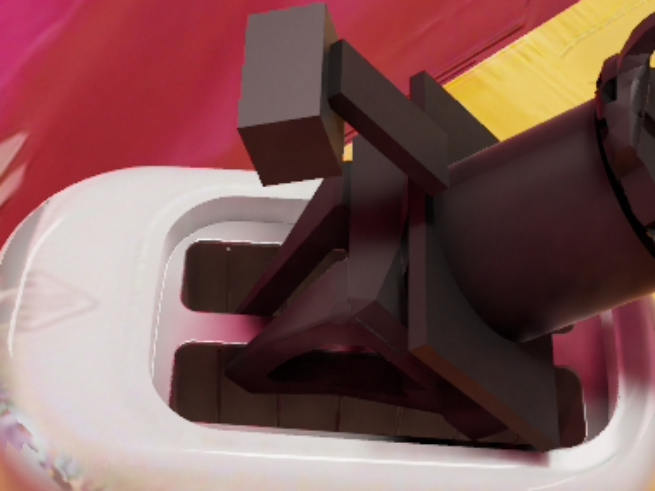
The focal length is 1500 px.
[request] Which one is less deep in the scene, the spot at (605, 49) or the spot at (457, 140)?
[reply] The spot at (457, 140).
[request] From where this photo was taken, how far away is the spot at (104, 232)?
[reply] 49.7 cm.
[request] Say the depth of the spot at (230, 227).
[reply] 51.8 cm.
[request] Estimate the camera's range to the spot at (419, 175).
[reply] 41.2 cm.
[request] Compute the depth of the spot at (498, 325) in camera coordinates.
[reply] 43.6 cm.
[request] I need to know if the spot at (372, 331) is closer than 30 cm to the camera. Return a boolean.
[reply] False
